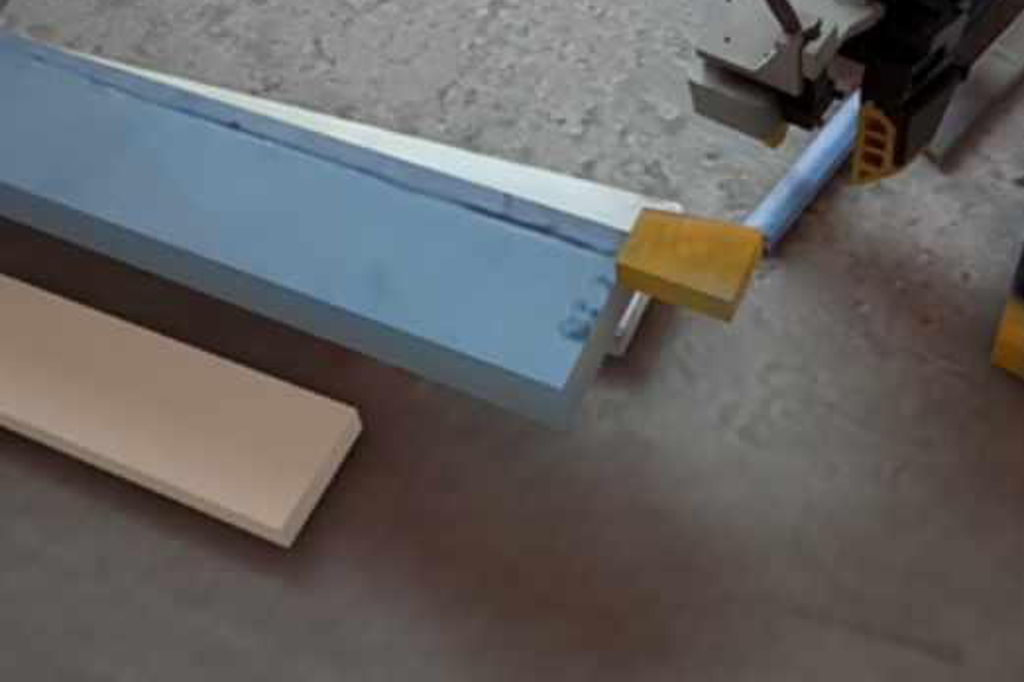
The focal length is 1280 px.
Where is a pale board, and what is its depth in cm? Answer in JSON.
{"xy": [158, 403], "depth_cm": 56.5}
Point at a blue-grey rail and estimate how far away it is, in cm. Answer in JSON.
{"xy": [280, 219], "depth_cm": 55.2}
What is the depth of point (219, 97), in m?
0.702
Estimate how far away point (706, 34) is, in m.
0.546
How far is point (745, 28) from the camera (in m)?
0.545
